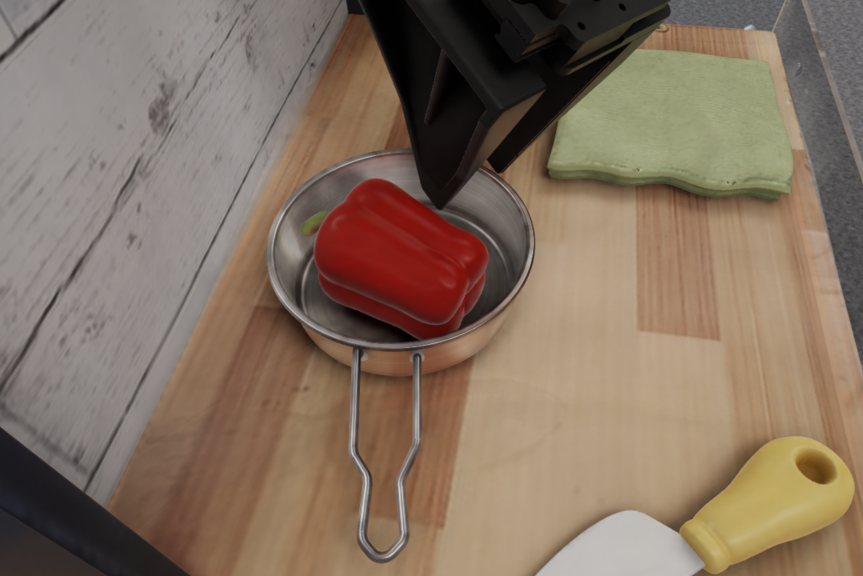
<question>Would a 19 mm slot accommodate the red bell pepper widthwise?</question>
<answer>No</answer>
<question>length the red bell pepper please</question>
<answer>Roughly 69 mm</answer>
